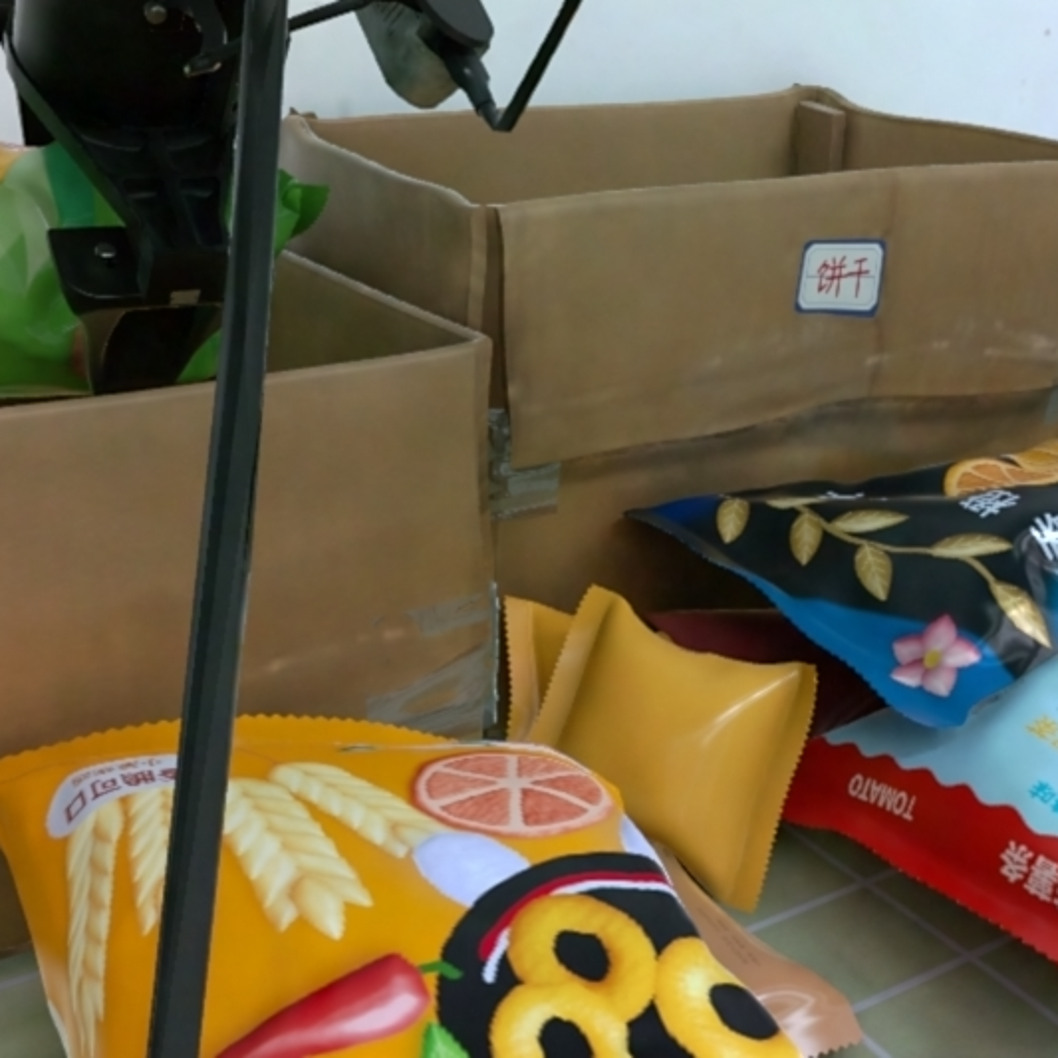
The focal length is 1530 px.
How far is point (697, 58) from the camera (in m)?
0.685
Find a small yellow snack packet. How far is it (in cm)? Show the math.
Pixel: (721, 781)
Edge pixels: (544, 702), (787, 791)
Size in the image = √((787 - 544)² + (791 - 702)²) = 259 px
Physical size ≈ 7.8 cm
Depth = focal length · physical size / size in the image = 1530 · 7.8 / 259 = 46.1 cm
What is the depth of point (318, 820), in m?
0.310
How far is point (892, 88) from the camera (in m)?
0.751
